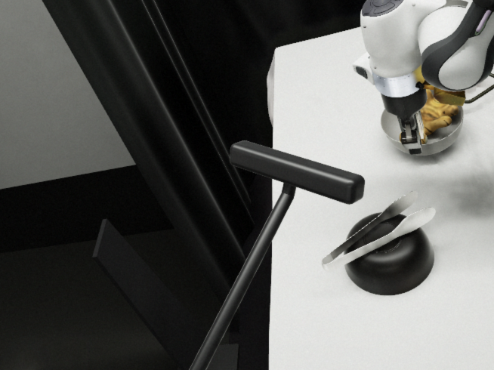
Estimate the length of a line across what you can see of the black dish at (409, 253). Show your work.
Actual span ≈ 15.5 cm
Opposite edges: (358, 287), (433, 248)
Span in pixels = √((433 - 358)² + (287 - 248)²) = 85 px
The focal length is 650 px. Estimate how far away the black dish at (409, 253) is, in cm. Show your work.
Depth = focal length · actual span / span in pixels = 650 · 15.5 / 85 = 118.5 cm
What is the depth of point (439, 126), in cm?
138.3
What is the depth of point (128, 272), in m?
1.690
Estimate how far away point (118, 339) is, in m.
2.272
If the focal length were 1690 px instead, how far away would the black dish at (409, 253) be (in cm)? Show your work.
Depth = focal length · actual span / span in pixels = 1690 · 15.5 / 85 = 308.2 cm
